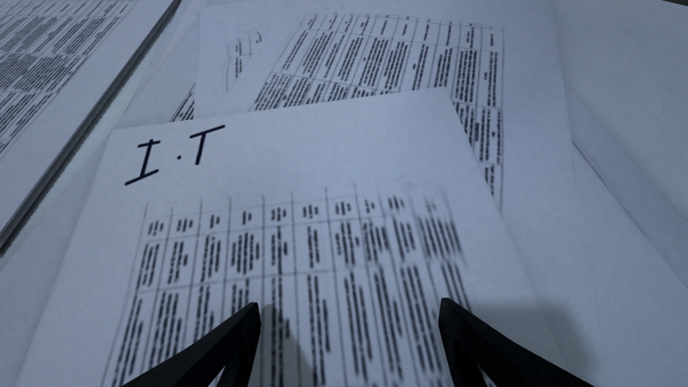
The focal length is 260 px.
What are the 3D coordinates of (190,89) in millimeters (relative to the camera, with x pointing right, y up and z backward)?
(-110, 75, -189)

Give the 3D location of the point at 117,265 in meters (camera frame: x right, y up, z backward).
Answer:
(-0.109, -0.035, -0.127)

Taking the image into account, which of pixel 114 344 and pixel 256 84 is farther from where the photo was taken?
pixel 256 84

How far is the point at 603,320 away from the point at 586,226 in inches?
1.65

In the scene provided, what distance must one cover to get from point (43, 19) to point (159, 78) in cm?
17.0

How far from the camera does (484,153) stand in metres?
0.147

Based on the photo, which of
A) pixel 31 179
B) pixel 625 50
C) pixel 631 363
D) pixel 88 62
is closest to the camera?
pixel 631 363

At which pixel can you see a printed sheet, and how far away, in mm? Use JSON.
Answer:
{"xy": [19, 213], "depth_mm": 152}

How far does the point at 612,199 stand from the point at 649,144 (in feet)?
0.186

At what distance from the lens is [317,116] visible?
164mm

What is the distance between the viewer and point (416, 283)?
115mm

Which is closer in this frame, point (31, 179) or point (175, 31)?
point (31, 179)

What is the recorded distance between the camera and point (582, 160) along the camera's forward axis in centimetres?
14.2

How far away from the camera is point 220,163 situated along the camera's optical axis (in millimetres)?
151

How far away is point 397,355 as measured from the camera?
103 mm

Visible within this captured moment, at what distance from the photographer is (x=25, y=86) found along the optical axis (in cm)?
20.0

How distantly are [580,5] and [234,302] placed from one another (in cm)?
33.3

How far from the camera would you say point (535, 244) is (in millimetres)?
122
